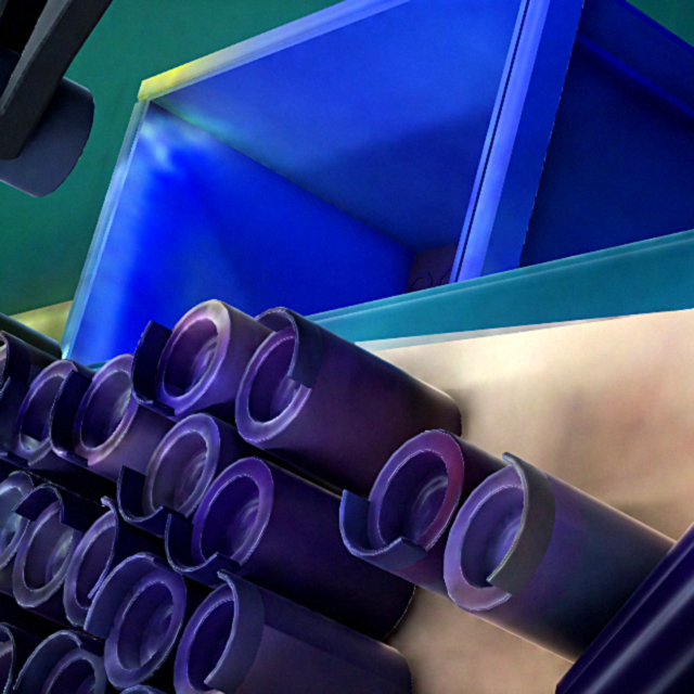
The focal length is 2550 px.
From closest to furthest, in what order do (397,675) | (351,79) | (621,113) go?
(397,675) < (621,113) < (351,79)

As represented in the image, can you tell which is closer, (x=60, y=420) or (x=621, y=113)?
(x=60, y=420)

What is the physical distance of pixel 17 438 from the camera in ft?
2.158

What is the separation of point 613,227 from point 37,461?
0.545m

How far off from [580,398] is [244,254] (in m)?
0.867

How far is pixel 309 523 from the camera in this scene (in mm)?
554

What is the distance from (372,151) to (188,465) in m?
0.793

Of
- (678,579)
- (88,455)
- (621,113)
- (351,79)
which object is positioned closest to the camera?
(678,579)

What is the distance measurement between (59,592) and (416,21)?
66.5 centimetres

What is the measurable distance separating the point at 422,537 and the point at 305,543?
5.7 centimetres

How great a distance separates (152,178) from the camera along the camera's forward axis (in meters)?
1.381

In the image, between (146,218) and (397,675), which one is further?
(146,218)

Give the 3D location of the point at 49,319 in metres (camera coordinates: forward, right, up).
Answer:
(2.621, -0.306, 0.028)

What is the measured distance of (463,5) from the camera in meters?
1.204

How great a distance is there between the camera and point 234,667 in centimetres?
52.8

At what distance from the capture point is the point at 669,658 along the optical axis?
0.457 metres

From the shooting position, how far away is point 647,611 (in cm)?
46.2

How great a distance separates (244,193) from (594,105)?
0.318 m

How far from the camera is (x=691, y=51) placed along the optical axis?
1.193 metres

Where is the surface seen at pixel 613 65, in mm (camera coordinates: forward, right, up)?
(1146, 120, 126)

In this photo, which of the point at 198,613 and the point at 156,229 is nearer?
the point at 198,613

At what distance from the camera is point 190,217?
139.3 cm

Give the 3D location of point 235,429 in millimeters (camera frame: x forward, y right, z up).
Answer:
(586, -25, -19)
